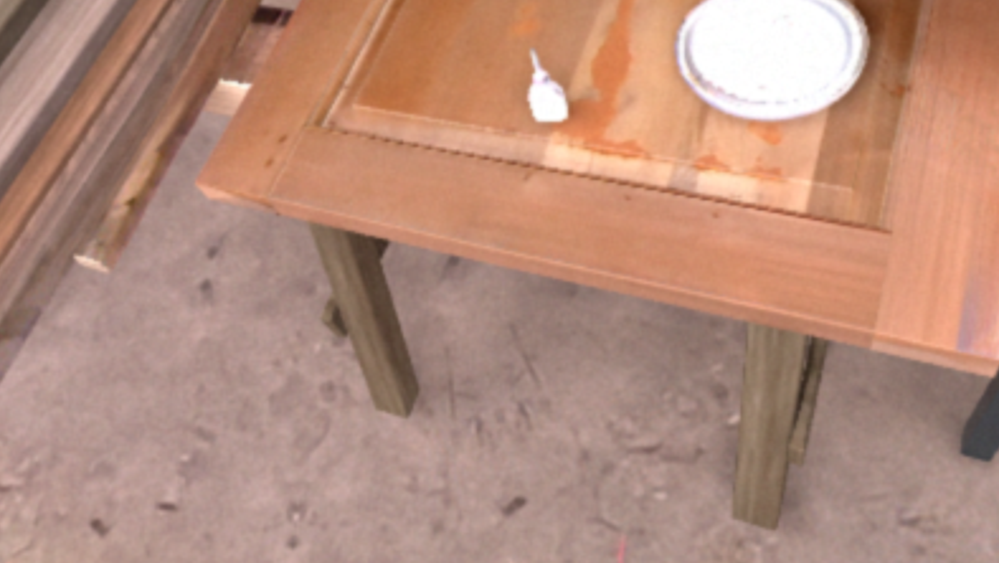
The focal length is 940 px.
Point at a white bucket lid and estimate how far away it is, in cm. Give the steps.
Location: (731, 46)
Endpoints: (675, 49), (867, 49)
Span in pixels = 867 - 675 = 192 px
Real span ≈ 18.6 cm
Depth = focal length · real span / span in pixels = 940 · 18.6 / 192 = 91.1 cm
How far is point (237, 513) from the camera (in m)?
1.684
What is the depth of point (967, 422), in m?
1.447
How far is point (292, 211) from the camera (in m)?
1.009
